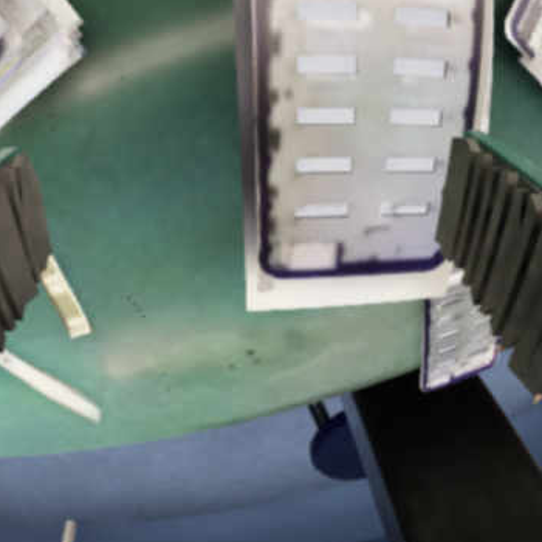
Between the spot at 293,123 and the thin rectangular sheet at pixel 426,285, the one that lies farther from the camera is the thin rectangular sheet at pixel 426,285.
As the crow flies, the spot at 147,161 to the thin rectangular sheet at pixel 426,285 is 15.5 cm.
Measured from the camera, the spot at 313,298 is 17.3 cm away.
